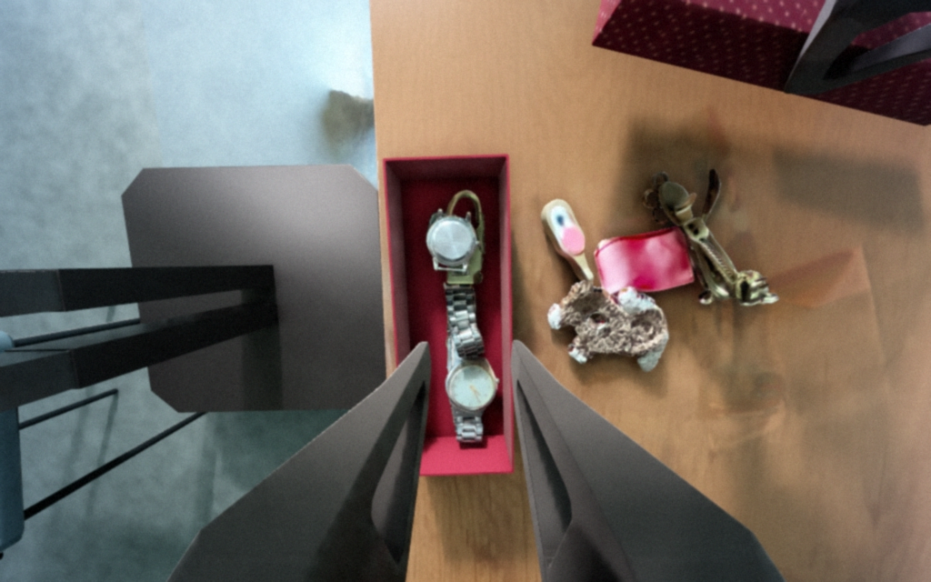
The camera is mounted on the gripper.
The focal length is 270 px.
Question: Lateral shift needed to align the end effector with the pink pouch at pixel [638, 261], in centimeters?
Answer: right 11

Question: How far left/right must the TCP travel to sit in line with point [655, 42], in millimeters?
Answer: right 84

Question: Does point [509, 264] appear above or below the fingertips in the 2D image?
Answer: above

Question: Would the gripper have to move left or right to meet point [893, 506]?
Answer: right

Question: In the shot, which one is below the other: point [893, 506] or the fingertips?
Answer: point [893, 506]

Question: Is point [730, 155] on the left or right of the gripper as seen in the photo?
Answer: right

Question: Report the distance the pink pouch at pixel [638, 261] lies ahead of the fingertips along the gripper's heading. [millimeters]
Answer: 74

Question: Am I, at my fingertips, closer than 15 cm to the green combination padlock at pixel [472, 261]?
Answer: yes

